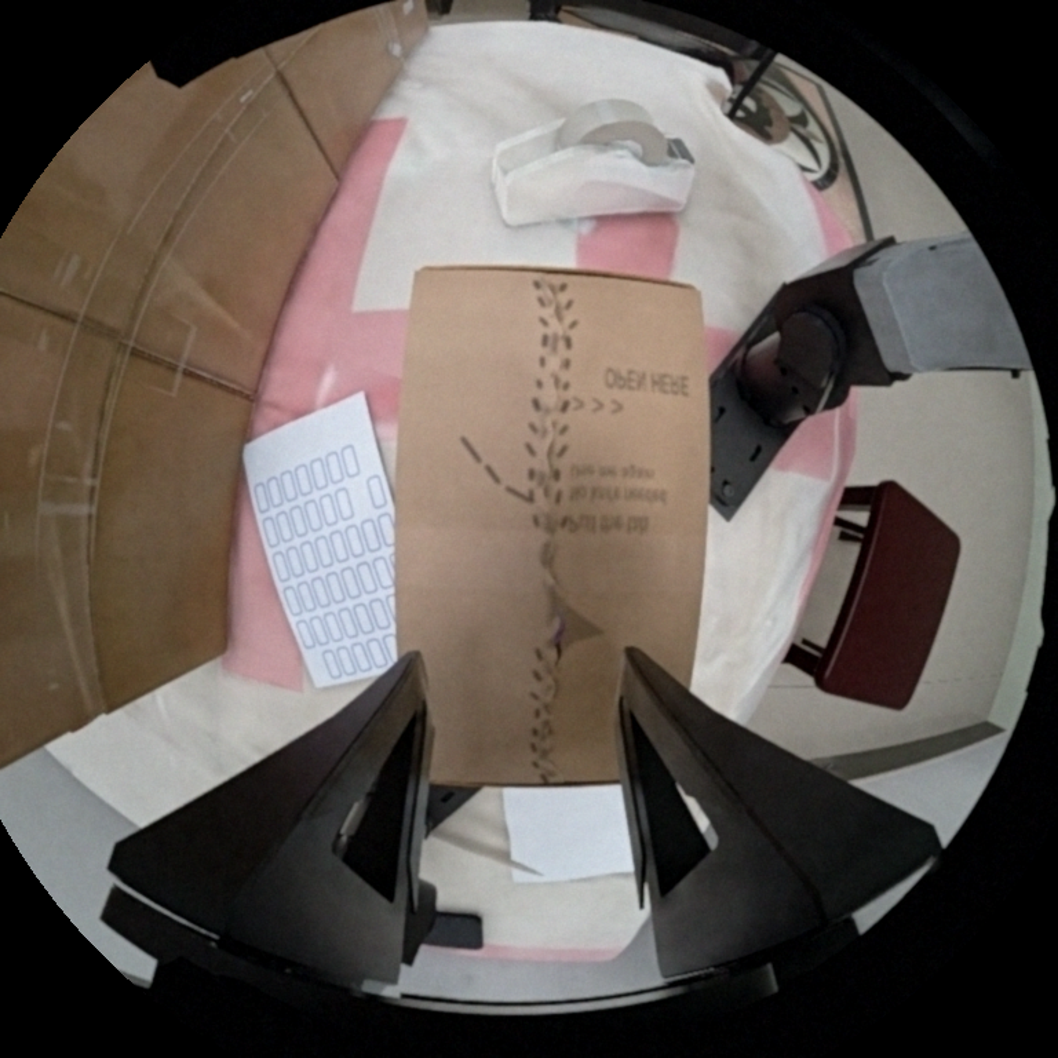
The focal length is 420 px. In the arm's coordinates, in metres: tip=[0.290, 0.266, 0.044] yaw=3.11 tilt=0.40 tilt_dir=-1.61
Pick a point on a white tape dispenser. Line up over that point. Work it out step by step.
White tape dispenser: at (610, 134)
Spot straight below the gripper: (519, 625)
Offset right in the picture: about 0.064 m
Offset up in the picture: about 0.286 m
Picture right, in the arm's axes = (cos(yaw), sin(yaw)) = (cos(3.11), sin(3.11)) = (-1.000, 0.032)
Picture up, in the arm's axes = (-sin(yaw), cos(yaw)) = (-0.032, -1.000)
Move = offset right * picture right + offset up * picture up = 0.064 * (-1.000, 0.032) + 0.286 * (-0.032, -1.000) = (-0.073, -0.284) m
Goal = tip + move = (0.290, 0.266) + (-0.073, -0.284) = (0.217, -0.018) m
Length of the move = sqrt((-0.073)^2 + (-0.284)^2) = 0.293 m
Lined up before the move (within 0.02 m)? 0.293 >= 0.02, so no
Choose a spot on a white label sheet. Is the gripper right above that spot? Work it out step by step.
White label sheet: at (347, 557)
Spot straight below the gripper: (519, 625)
Offset right in the picture: about -0.120 m
Offset up in the picture: about 0.007 m
Picture right, in the arm's axes = (cos(yaw), sin(yaw)) = (cos(3.11), sin(3.11)) = (-1.000, 0.032)
Picture up, in the arm's axes = (-sin(yaw), cos(yaw)) = (-0.032, -1.000)
Move = offset right * picture right + offset up * picture up = -0.120 * (-1.000, 0.032) + 0.007 * (-0.032, -1.000) = (0.120, -0.011) m
Goal = tip + move = (0.290, 0.266) + (0.120, -0.011) = (0.410, 0.255) m
Length of the move = sqrt(0.120^2 + (-0.011)^2) = 0.121 m
Lined up (within 0.02 m)? 0.121 >= 0.02, so no
